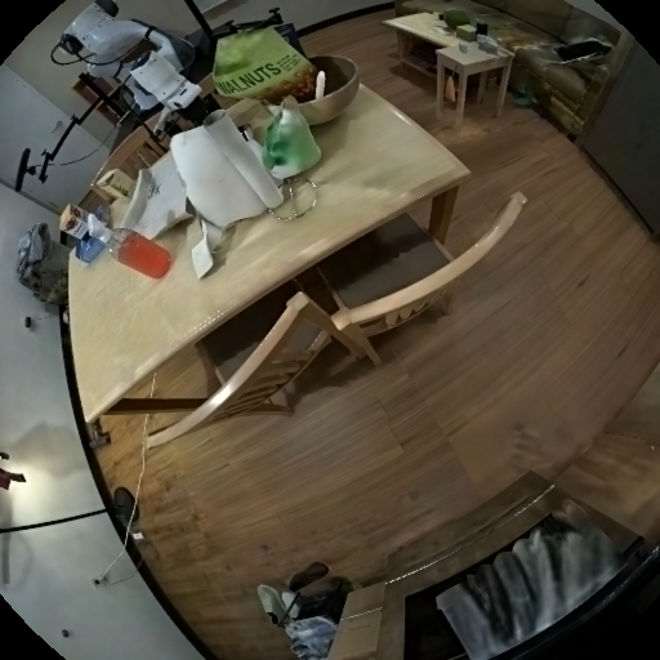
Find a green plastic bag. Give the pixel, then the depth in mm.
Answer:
(289, 138), 531 mm

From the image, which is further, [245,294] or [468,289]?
[468,289]

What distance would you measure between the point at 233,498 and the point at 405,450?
35.63 inches

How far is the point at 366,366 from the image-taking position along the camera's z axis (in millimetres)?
1263

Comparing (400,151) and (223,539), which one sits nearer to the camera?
(400,151)

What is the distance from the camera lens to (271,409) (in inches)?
43.88

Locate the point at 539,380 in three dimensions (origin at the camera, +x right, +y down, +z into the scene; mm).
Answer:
(945, 230, 1064)

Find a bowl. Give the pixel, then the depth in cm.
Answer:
[331,72], 61.3 cm

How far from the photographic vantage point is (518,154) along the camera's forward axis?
1268mm

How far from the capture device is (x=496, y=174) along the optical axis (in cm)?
127.9

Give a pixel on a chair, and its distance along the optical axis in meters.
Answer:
(396, 276), 0.873 meters

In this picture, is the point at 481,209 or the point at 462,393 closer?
the point at 462,393

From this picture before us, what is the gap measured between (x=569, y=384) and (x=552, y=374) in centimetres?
11.4

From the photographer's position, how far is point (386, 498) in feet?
3.702

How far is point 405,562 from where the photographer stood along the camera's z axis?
902 mm

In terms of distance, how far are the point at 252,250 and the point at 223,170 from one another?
194 millimetres

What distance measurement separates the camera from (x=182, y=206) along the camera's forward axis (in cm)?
63.7

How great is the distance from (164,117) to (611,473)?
5.955 feet

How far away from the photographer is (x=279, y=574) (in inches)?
45.08

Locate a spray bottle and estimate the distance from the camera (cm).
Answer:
(143,252), 57.7 cm

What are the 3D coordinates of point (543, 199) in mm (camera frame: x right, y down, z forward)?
(1180, -724, 1193)
